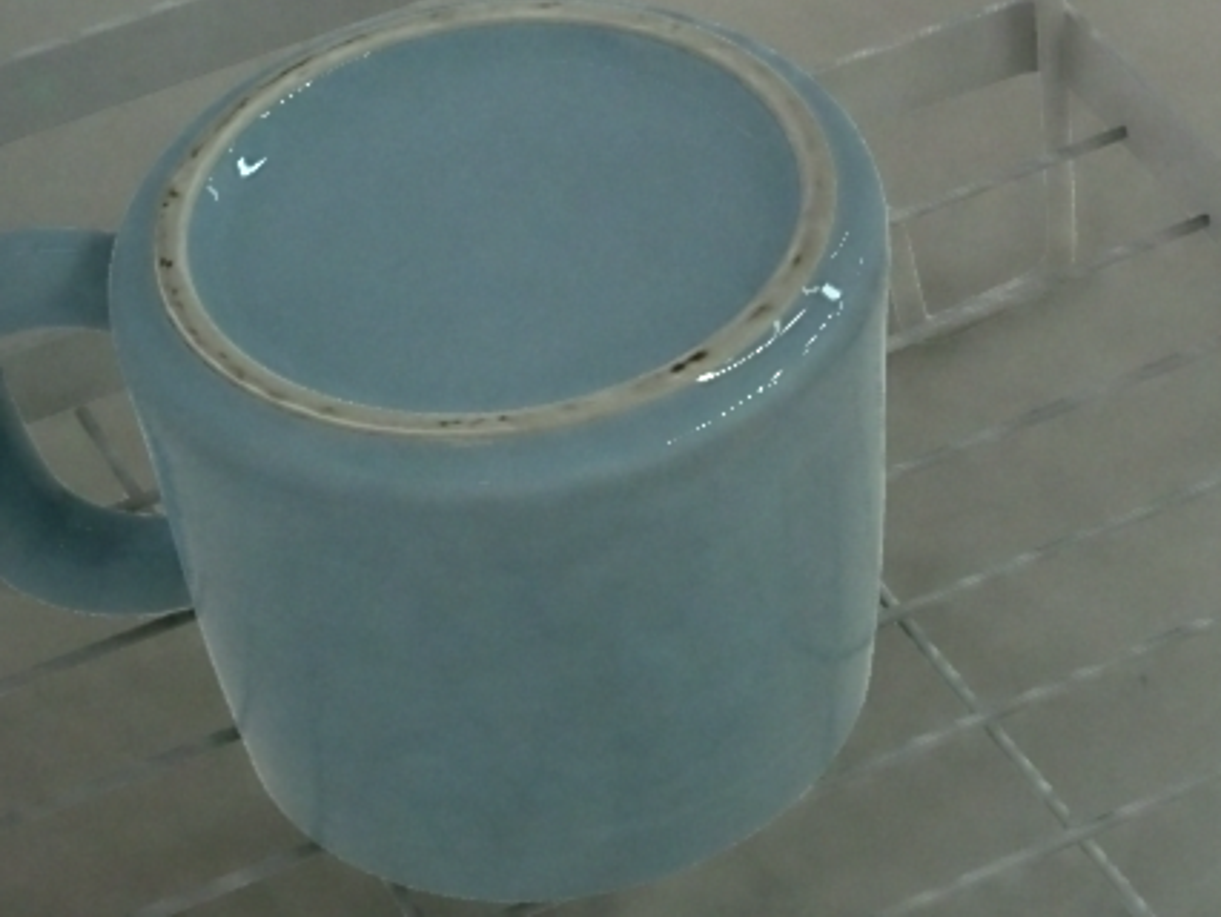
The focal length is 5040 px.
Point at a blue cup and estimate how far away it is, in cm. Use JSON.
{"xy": [557, 545], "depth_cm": 64.0}
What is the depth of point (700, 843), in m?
0.691
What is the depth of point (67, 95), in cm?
74.7
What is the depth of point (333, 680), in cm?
66.3
